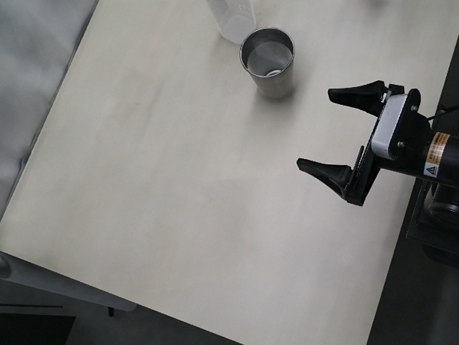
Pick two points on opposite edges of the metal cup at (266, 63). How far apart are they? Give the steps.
Physical span ≈ 8.2 cm
Edges: (241, 63), (293, 63)
Span in pixels = 293 - 241 = 52 px
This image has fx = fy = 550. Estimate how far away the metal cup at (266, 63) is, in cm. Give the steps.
Depth = focal length × physical span / span in pixels = 550 × 8.2 / 52 = 86.7 cm
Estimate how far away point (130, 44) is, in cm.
106.6
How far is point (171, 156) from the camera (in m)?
0.991
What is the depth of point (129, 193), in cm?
98.6
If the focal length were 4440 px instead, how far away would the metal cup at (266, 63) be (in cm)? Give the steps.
Depth = focal length × physical span / span in pixels = 4440 × 8.2 / 52 = 700.2 cm
